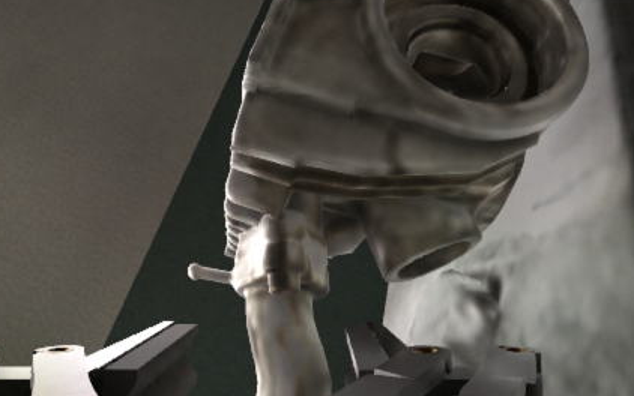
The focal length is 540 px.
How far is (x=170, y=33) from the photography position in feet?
3.882

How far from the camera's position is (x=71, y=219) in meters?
0.919

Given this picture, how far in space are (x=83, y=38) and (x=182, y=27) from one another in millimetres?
212

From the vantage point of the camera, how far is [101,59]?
3.575 feet

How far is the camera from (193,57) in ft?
3.850

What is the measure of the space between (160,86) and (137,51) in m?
0.097

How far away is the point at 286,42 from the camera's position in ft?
0.525

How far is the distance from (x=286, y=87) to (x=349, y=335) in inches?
2.97

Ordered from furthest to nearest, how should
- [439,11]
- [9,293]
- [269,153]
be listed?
[9,293] → [439,11] → [269,153]

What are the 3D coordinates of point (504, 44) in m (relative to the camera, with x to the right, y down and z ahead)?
(0.068, -0.056, 0.195)

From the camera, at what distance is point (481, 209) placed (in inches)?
7.79

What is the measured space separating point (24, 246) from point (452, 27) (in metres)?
0.861

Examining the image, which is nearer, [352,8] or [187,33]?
[352,8]

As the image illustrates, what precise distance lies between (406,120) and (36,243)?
0.871m

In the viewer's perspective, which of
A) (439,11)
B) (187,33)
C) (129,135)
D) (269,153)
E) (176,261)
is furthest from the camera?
(187,33)

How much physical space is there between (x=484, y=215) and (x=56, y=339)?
803 mm

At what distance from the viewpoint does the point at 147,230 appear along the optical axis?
3.139 feet

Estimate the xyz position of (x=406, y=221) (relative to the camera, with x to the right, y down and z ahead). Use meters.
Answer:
(0.031, 0.008, 0.185)

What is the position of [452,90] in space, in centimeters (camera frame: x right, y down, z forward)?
(6.4, -5.1, 25.5)

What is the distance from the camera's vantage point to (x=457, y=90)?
0.254m

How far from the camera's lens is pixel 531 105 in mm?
162

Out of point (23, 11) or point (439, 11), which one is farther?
point (23, 11)
